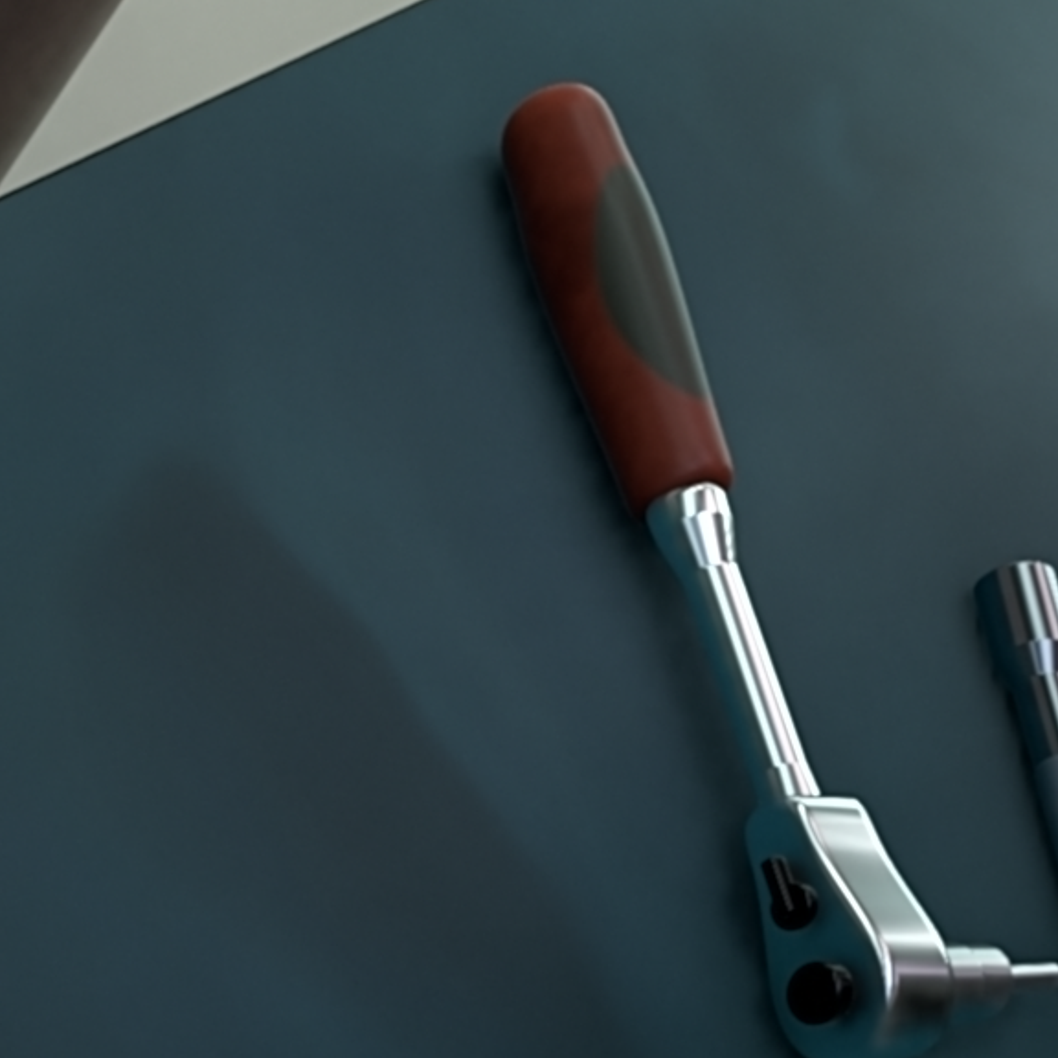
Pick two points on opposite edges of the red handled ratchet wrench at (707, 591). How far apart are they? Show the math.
True size ≈ 16.9 cm
Opposite edges: (523, 250), (945, 1030)
Apparent size = √((945 − 523)² + (1030 − 250)²) = 887 px
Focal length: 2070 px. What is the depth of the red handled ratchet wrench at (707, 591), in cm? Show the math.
Depth = focal length × true size / apparent size = 2070 × 16.9 / 887 = 39.4 cm
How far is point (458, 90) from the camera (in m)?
0.435
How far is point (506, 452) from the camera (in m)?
0.386
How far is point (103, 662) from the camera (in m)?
0.310
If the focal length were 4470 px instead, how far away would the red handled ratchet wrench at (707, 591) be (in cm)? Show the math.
Depth = focal length × true size / apparent size = 4470 × 16.9 / 887 = 85.2 cm
